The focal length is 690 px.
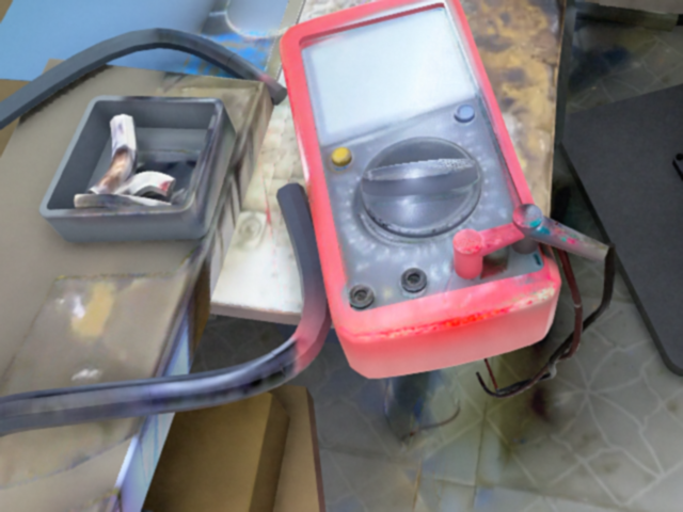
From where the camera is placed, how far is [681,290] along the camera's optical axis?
1.00 m

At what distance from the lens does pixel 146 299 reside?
295 millimetres

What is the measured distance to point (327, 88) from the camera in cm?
30.9

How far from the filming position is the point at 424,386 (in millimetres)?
1020

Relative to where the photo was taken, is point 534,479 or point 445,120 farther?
point 534,479

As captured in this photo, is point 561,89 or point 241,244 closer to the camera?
point 241,244

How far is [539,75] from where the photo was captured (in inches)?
13.73

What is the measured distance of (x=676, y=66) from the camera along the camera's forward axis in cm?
124.4

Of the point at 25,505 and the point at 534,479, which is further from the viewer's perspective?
the point at 534,479

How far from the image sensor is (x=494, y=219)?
0.854 feet

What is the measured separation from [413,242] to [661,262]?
2.904ft

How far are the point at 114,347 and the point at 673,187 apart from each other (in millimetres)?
1020

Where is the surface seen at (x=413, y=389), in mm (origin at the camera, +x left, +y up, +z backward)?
(-106, -198, -1020)

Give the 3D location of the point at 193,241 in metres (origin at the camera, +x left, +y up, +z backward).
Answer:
(0.066, 0.006, -0.307)

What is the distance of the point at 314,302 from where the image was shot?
286 mm

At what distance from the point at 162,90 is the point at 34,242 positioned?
10.2cm

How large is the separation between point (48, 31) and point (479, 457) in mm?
769
